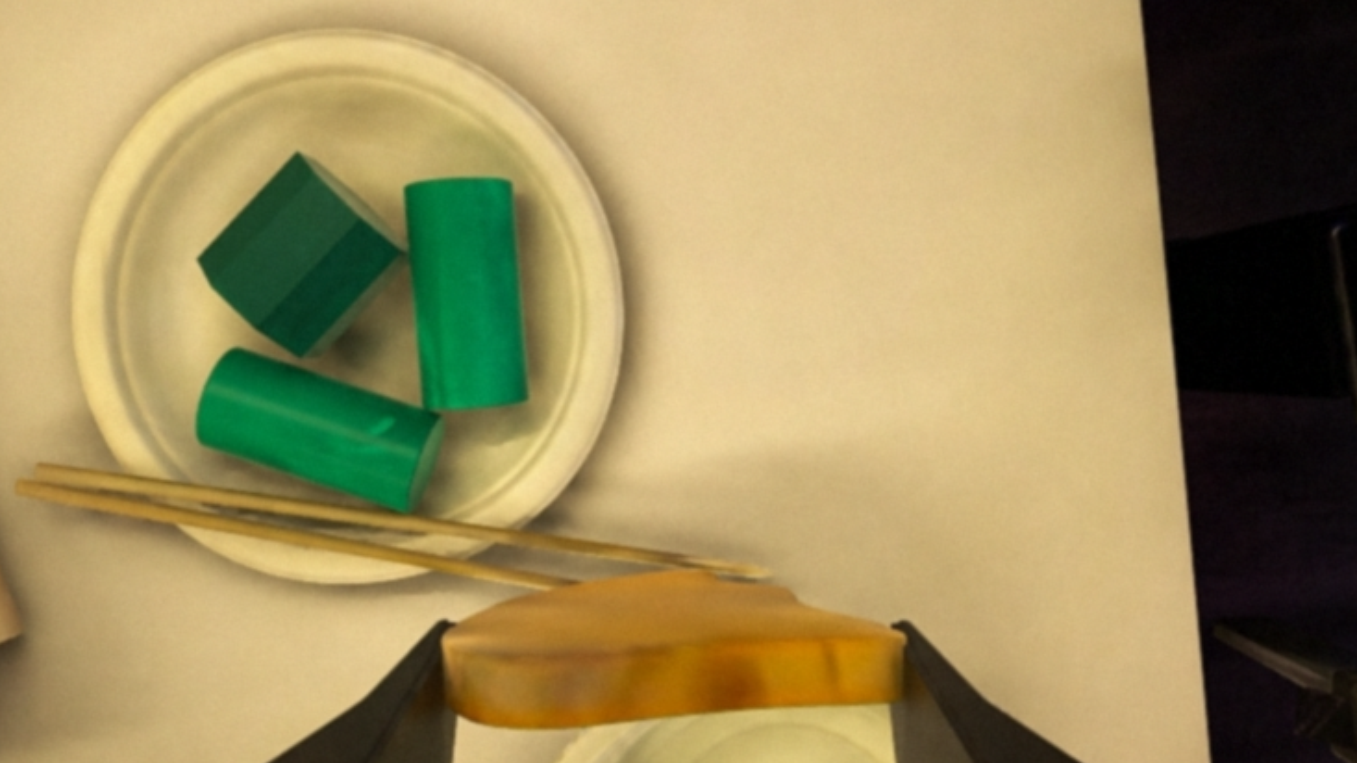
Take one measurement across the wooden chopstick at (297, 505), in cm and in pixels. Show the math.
Actual span ~ 20.4 cm
Edge pixels: (34, 470), (773, 571)
Apparent span = sqrt((773 - 34)**2 + (571 - 470)**2) = 746 px
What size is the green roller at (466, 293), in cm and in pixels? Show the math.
Actual span ~ 5.9 cm
Edge pixels: (457, 177), (475, 407)
Apparent span = sqrt((475 - 457)**2 + (407 - 177)**2) = 231 px
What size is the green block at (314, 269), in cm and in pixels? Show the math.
Actual span ~ 4.0 cm
Edge pixels: (246, 204), (360, 313)
Apparent span = sqrt((360 - 246)**2 + (313 - 204)**2) = 158 px
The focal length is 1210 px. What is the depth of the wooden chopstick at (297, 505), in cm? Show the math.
Depth = focal length * actual span / apparent span = 1210 * 20.4 / 746 = 33.1 cm
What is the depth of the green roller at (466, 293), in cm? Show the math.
Depth = focal length * actual span / apparent span = 1210 * 5.9 / 231 = 30.9 cm
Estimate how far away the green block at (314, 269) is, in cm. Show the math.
Depth = focal length * actual span / apparent span = 1210 * 4.0 / 158 = 30.6 cm
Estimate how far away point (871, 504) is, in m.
0.351
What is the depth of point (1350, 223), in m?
0.442
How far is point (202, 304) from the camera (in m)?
0.345
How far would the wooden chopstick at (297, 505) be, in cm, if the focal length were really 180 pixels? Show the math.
Depth = focal length * actual span / apparent span = 180 * 20.4 / 746 = 4.9 cm
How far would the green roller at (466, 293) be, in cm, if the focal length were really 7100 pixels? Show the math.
Depth = focal length * actual span / apparent span = 7100 * 5.9 / 231 = 181.3 cm
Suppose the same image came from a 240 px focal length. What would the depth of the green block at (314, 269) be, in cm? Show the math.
Depth = focal length * actual span / apparent span = 240 * 4.0 / 158 = 6.1 cm
